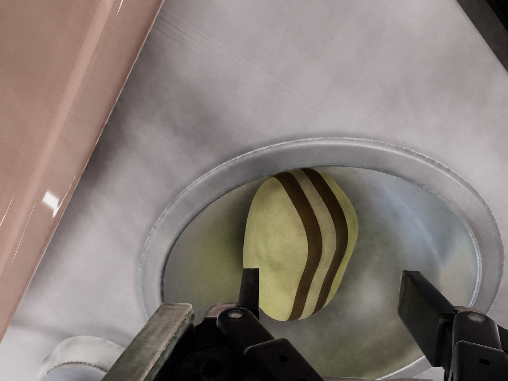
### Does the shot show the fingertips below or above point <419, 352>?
above

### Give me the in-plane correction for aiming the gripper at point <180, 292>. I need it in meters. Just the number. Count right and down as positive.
(-0.072, 0.016)

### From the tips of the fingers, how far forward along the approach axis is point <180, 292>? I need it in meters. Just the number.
0.021

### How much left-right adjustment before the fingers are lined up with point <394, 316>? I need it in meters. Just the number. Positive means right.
0.049

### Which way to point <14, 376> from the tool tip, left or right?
left

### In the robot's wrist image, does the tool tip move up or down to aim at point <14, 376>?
down

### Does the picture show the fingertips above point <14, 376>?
yes

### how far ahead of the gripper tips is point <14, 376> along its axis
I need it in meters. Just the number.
0.021

